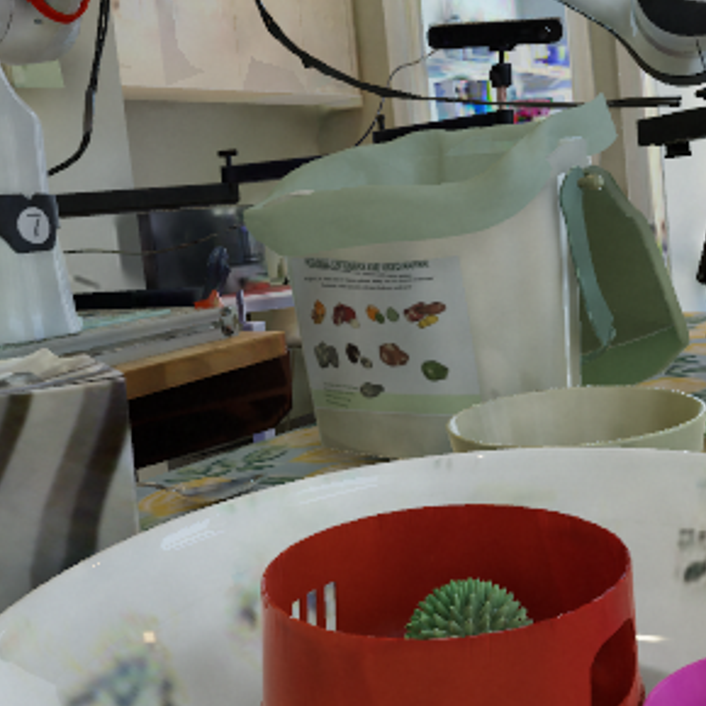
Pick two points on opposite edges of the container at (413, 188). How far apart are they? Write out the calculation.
Real size ≈ 28.7 cm
Endpoints: (244, 223), (608, 148)
Size in the image = √((608 − 244)² + (223 − 148)²) = 372 px
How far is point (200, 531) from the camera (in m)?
0.409
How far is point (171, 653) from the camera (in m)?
0.362
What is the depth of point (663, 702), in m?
0.296
